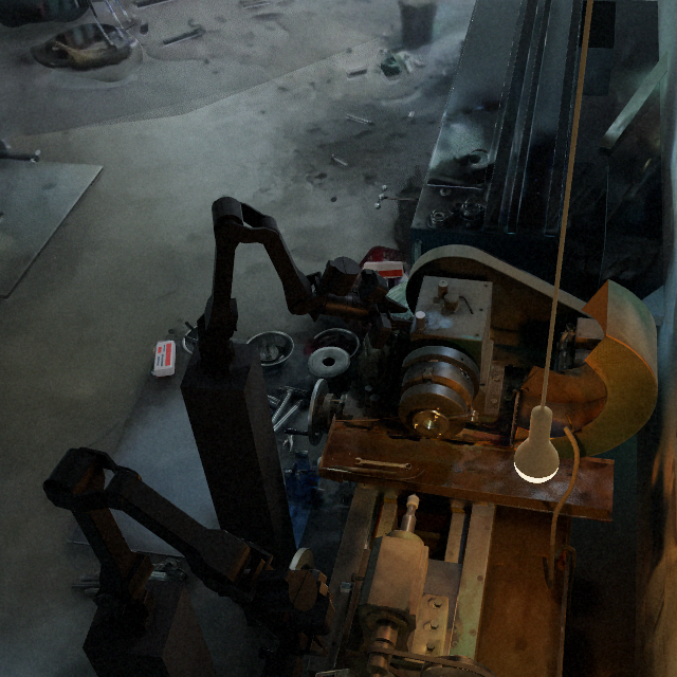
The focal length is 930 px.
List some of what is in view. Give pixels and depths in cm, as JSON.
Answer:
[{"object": "lathe chuck", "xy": [424, 391], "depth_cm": 192.3}]

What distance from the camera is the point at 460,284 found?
7.050 ft

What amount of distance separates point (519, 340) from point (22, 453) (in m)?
1.872

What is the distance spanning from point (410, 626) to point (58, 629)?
1.503m

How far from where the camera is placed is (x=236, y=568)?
51.62 inches

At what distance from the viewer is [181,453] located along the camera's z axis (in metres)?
3.181

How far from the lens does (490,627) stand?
6.856 feet

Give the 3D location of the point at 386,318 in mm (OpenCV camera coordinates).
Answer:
(100, -41, 1919)

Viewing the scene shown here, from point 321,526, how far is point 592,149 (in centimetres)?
163.5

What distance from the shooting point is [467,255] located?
2159 mm

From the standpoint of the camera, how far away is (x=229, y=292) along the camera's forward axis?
1858mm

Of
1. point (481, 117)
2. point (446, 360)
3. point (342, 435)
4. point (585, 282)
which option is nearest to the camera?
point (446, 360)

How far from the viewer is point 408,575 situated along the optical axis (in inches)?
64.65

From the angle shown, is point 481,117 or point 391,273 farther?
point 391,273

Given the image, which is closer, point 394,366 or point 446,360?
point 446,360

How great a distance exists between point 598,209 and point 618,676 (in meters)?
1.310

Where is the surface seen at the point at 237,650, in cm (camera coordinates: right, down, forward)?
(-28.7, 88.6, 263.8)

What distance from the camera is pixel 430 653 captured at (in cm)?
171.1
